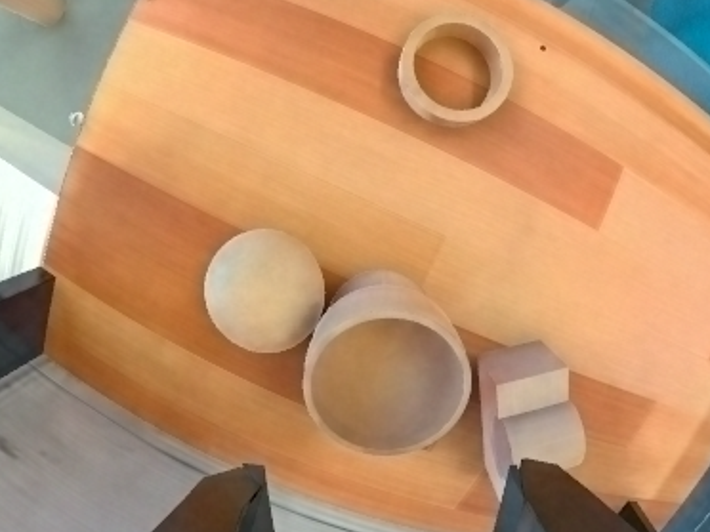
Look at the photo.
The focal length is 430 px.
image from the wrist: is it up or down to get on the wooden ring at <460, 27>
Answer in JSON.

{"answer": "up"}

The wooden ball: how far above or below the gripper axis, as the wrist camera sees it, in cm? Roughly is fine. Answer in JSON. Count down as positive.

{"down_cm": -4}

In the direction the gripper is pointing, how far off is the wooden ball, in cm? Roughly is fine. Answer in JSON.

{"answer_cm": 5}

